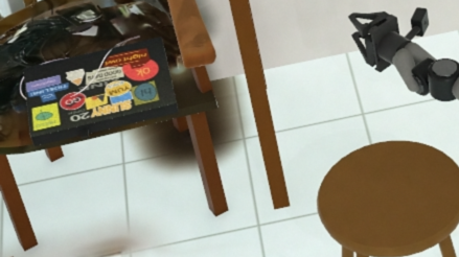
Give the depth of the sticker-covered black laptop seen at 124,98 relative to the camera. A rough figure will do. 3.5 m
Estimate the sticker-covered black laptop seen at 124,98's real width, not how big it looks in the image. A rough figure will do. 0.3 m
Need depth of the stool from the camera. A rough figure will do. 3.0 m
